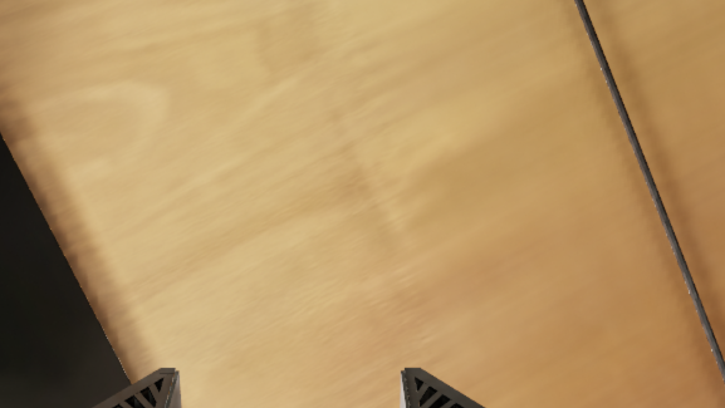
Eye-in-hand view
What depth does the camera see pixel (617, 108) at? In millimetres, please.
approximately 412 millimetres
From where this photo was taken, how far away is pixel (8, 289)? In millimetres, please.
approximately 355 millimetres
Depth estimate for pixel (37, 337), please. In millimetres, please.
approximately 358 millimetres
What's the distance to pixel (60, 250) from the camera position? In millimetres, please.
approximately 360 millimetres
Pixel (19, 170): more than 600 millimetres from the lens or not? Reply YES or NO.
NO
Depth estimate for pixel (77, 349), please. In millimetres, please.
approximately 362 millimetres
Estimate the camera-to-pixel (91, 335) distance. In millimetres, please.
approximately 364 millimetres
